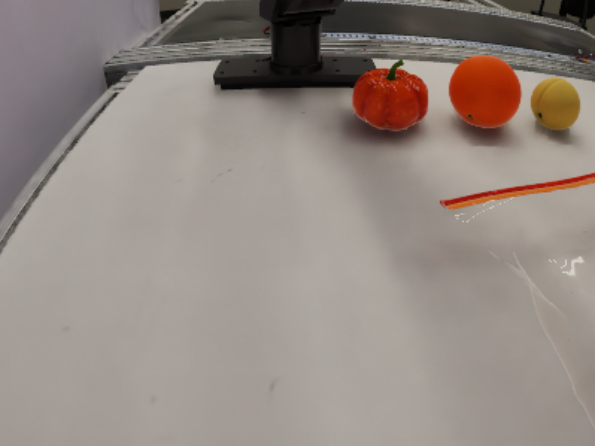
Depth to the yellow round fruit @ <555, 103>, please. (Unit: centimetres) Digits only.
34.9

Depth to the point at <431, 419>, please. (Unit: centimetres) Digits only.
16.7

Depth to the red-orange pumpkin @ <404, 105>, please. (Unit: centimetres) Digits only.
34.1

